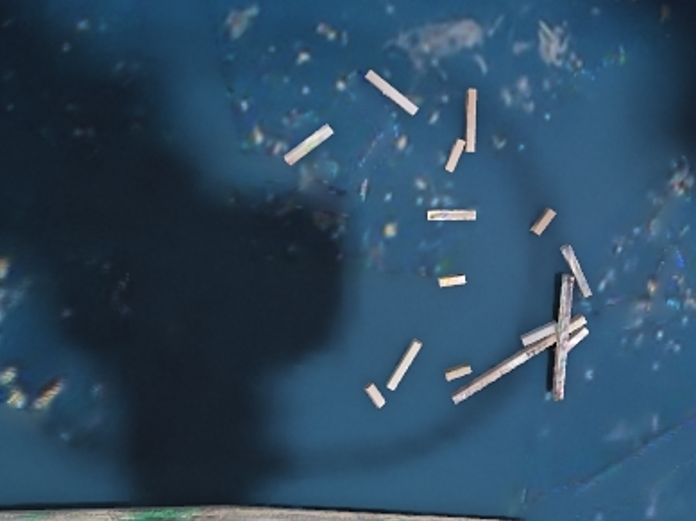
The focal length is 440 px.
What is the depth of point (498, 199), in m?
0.190
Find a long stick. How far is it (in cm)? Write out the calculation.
Position in the image: (560, 348)
Endpoints: (556, 400), (568, 275)
Size in pixels = √((568 - 556)² + (400 - 275)²) = 126 px
Actual size ≈ 5.7 cm
Depth = focal length · actual size / size in pixels = 440 · 5.7 / 126 = 19.9 cm
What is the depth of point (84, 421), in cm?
18.9
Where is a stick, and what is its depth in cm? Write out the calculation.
Position in the image: (471, 389)
Endpoints: (452, 399), (558, 333)
Size in pixels = √((558 - 452)² + (399 - 333)²) = 125 px
Actual size ≈ 5.5 cm
Depth = focal length · actual size / size in pixels = 440 · 5.5 / 125 = 19.4 cm
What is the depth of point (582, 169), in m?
0.191
